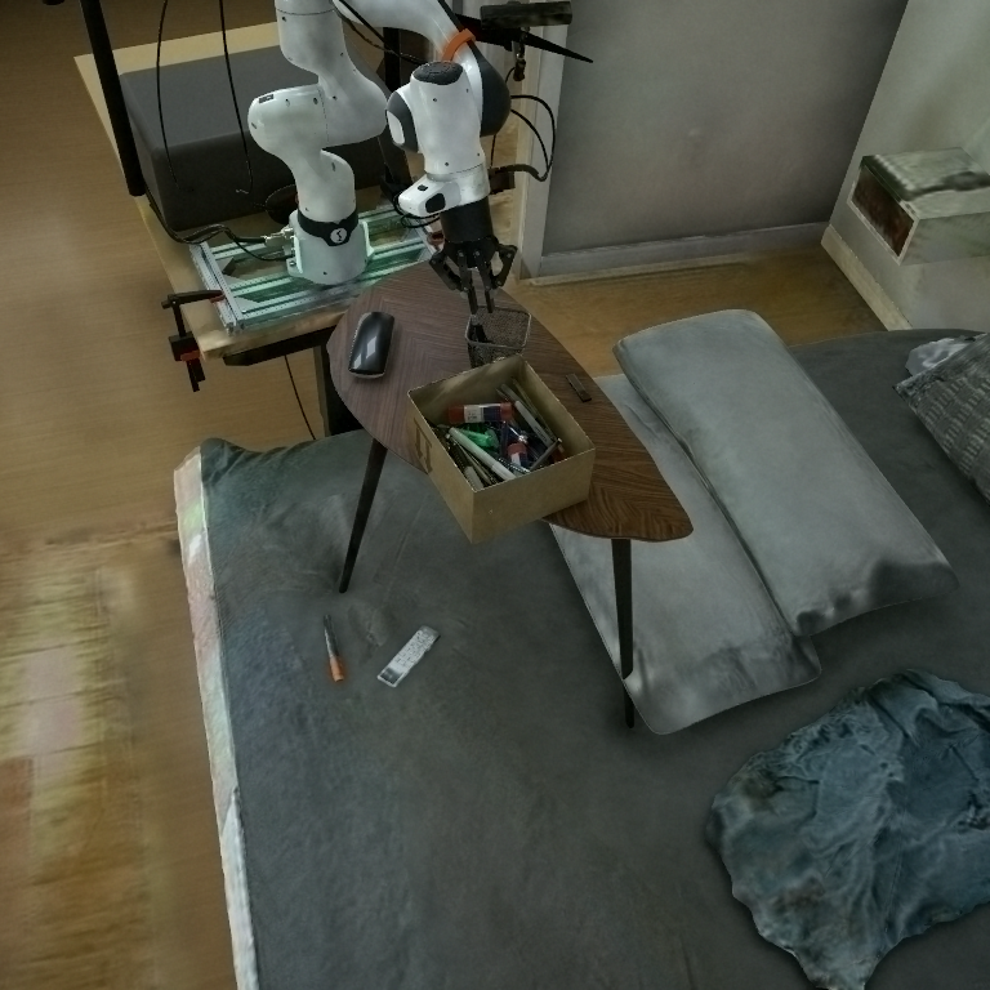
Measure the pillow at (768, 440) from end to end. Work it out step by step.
Real size ≈ 71.7 cm
Edges: (689, 318), (877, 609)
Apparent size = √((877 − 689)² + (609 − 318)²) = 346 px
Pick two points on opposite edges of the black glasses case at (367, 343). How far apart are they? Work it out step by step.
Real size ≈ 6.5 cm
Edges: (353, 341), (390, 348)
Apparent size = √((390 − 353)² + (348 − 341)²) = 38 px
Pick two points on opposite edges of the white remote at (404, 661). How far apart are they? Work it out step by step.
Real size ≈ 13.9 cm
Edges: (385, 683), (433, 629)
Apparent size = √((433 − 385)² + (683 − 629)²) = 72 px
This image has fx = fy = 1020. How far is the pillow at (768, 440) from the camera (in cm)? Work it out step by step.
Distance from the camera = focal length × real size / apparent size = 1020 × 71.7 / 346 = 211.4 cm
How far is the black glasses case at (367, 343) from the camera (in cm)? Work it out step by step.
Distance from the camera = focal length × real size / apparent size = 1020 × 6.5 / 38 = 174.5 cm
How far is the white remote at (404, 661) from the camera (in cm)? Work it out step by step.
Distance from the camera = focal length × real size / apparent size = 1020 × 13.9 / 72 = 196.9 cm
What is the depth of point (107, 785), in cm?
220.1
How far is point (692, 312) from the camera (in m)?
3.381
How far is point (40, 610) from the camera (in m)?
2.480
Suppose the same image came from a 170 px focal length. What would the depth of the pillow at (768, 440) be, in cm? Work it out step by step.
Distance from the camera = focal length × real size / apparent size = 170 × 71.7 / 346 = 35.2 cm
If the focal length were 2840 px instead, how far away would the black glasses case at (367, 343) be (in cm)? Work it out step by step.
Distance from the camera = focal length × real size / apparent size = 2840 × 6.5 / 38 = 485.8 cm
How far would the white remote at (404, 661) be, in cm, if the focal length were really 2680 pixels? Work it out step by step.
Distance from the camera = focal length × real size / apparent size = 2680 × 13.9 / 72 = 517.4 cm
